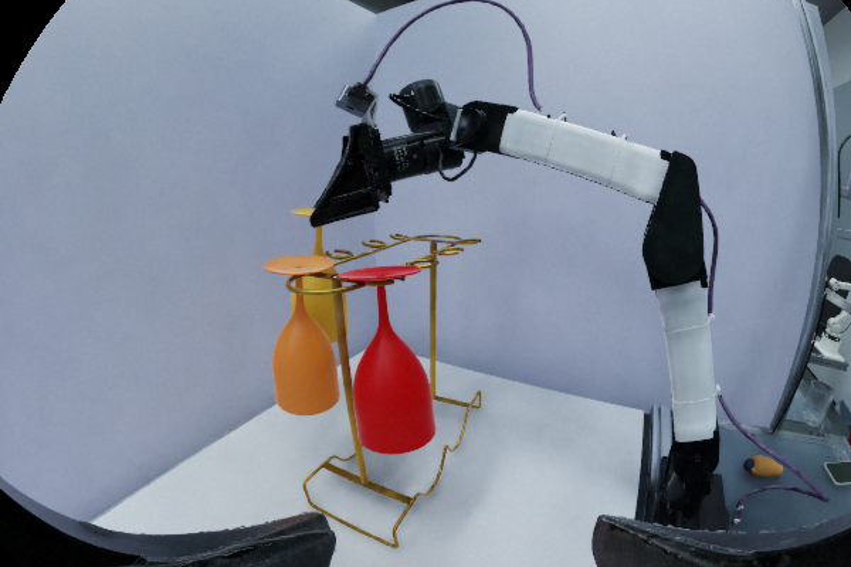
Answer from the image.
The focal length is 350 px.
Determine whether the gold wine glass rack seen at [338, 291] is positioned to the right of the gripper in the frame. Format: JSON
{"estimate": false}
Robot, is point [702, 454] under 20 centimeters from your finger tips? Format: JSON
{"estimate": false}
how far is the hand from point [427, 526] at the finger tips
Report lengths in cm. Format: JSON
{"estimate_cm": 38.7}
